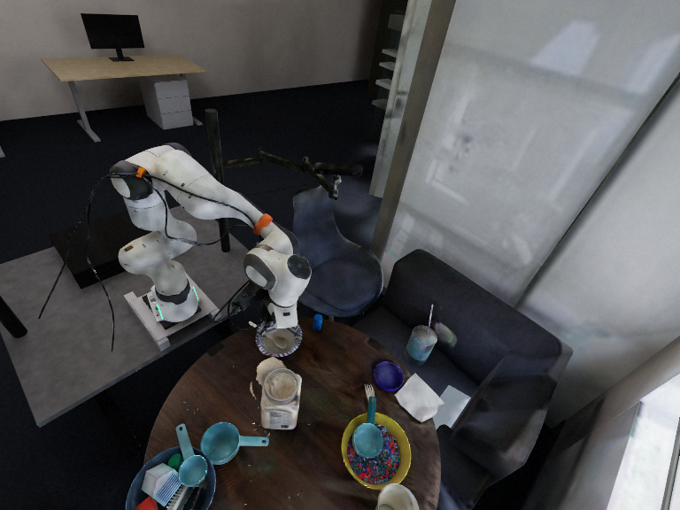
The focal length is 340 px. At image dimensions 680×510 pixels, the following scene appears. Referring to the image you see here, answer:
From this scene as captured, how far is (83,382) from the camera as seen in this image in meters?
1.173

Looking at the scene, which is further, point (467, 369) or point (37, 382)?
point (467, 369)

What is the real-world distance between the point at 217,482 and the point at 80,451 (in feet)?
4.770

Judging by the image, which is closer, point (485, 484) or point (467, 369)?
point (485, 484)

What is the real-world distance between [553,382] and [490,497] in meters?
0.805

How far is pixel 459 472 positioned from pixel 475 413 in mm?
235

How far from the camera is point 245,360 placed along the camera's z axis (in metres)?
1.044

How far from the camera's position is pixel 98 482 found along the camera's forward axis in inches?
64.26

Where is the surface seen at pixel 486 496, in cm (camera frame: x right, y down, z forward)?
(78.8, 129.7, 181.0)

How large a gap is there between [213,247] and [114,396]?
107.5 centimetres

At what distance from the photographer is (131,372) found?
4.048ft

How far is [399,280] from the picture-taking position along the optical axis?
6.737 feet

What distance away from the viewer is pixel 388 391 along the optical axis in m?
1.031

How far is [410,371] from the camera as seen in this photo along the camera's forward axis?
1893 mm

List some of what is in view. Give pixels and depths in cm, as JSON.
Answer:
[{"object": "white paper", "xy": [410, 395], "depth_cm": 102.5}, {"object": "purple lid", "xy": [385, 381], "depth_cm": 105.4}, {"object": "teal measuring cup", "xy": [213, 445], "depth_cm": 85.5}, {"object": "blue-grey bowl", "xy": [164, 457], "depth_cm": 78.0}, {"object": "clear container", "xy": [282, 391], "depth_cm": 85.9}, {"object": "teal utensil", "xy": [371, 451], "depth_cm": 86.7}]

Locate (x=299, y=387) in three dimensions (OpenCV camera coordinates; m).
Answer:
(-0.105, 0.345, 0.878)

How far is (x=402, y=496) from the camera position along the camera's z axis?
76.5 centimetres

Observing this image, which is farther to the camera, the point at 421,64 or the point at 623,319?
the point at 421,64
